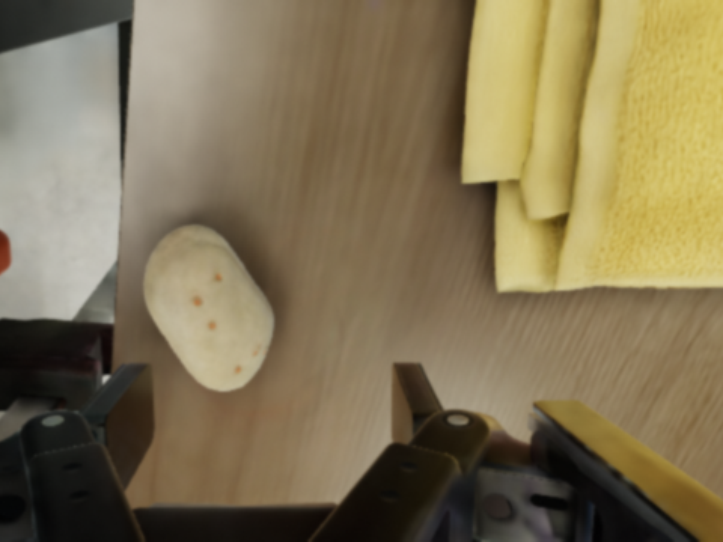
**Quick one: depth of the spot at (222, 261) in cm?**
20.7

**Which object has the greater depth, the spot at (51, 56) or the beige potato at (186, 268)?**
spot at (51, 56)

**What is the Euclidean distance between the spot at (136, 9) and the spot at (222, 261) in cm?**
8.4

